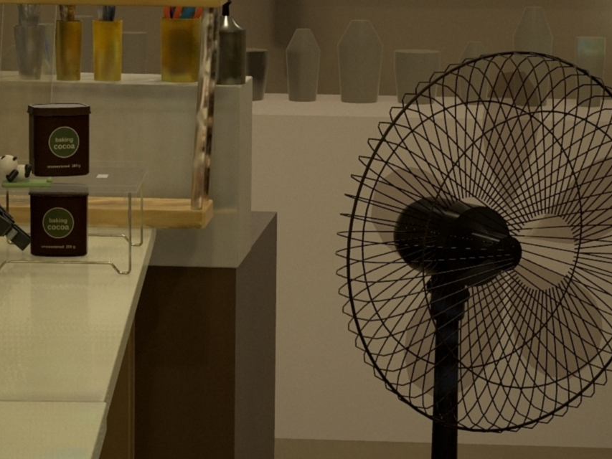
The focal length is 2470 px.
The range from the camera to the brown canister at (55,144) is 4.0 meters.
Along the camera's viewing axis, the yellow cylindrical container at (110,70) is 4.5 meters out.
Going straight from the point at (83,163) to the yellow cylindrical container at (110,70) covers 0.5 meters.
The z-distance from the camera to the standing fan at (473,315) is 4.1 meters.
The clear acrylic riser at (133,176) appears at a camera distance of 4.0 meters.
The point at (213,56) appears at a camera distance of 4.4 meters.
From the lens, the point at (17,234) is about 4.0 meters away.
